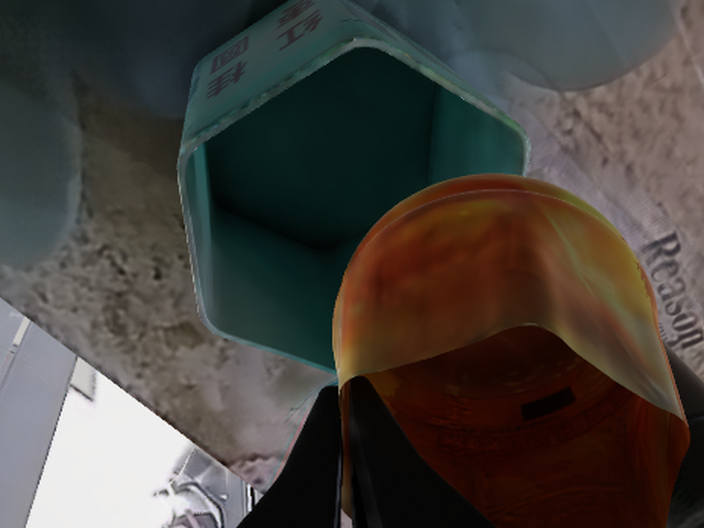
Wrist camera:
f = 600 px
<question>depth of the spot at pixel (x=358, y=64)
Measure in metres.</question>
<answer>The depth of the spot at pixel (x=358, y=64) is 0.236 m.</answer>
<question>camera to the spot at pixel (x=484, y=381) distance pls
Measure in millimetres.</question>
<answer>The z-distance from the camera to the spot at pixel (x=484, y=381) is 161 mm.</answer>
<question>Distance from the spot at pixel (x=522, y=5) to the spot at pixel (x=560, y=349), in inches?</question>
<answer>Measured in 3D, the distance from the spot at pixel (x=560, y=349) to the spot at pixel (x=522, y=5) is 6.0 in.</answer>
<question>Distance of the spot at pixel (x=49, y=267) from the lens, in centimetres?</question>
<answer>The spot at pixel (x=49, y=267) sits 26.0 cm from the camera.</answer>
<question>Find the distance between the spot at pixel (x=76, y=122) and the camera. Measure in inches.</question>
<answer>The z-distance from the camera to the spot at pixel (x=76, y=122) is 9.2 in.</answer>
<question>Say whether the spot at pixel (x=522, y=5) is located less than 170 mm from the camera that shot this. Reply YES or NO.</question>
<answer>NO</answer>
